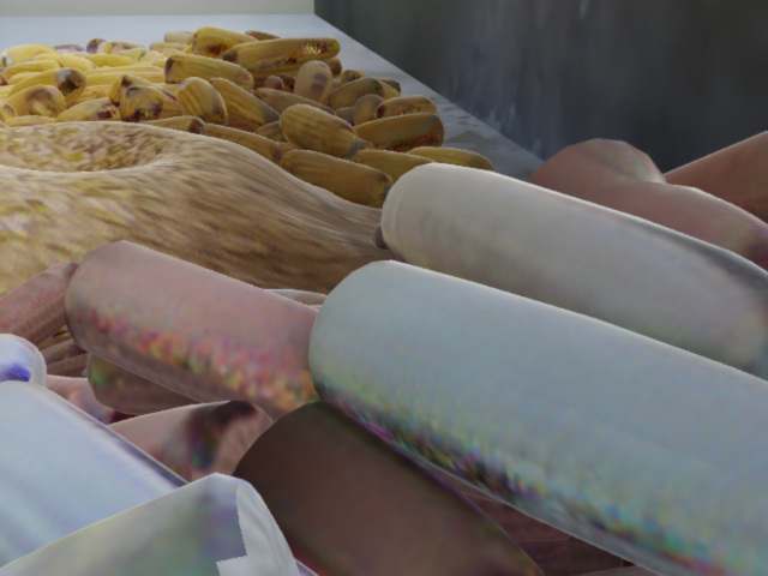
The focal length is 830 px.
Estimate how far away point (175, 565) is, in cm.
11.6
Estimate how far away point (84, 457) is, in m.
0.177
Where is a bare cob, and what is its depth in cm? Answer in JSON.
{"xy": [696, 431], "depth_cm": 13.2}
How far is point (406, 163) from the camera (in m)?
1.004
